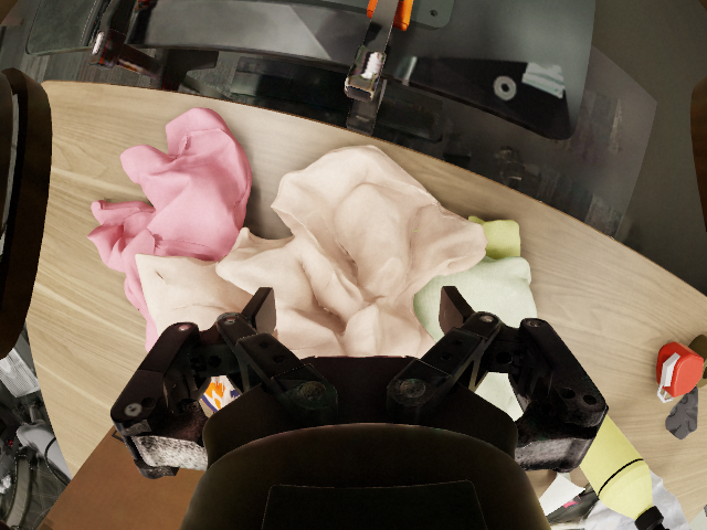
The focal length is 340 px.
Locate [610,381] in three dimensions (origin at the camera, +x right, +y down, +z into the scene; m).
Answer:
(0.364, 0.165, 0.360)

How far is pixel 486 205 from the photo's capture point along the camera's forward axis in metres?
0.297

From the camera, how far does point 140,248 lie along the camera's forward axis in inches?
9.13

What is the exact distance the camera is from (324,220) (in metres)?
0.271

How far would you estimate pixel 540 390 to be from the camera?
94 mm

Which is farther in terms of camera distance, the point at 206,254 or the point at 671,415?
the point at 671,415

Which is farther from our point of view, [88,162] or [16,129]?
[16,129]

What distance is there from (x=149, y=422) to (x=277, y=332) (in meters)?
0.158

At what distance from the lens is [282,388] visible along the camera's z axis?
0.079 metres

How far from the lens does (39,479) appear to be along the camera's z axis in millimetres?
689

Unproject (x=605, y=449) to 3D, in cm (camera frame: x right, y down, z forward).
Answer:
(32.2, 23.6, 29.9)

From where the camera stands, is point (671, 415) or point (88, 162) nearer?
point (88, 162)

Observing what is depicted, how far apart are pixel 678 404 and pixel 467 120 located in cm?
90.5

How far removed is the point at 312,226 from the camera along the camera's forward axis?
25.3 centimetres

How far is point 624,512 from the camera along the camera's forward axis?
0.750ft

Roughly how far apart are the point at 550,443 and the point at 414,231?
0.231 metres

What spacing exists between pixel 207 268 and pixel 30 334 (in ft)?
1.447
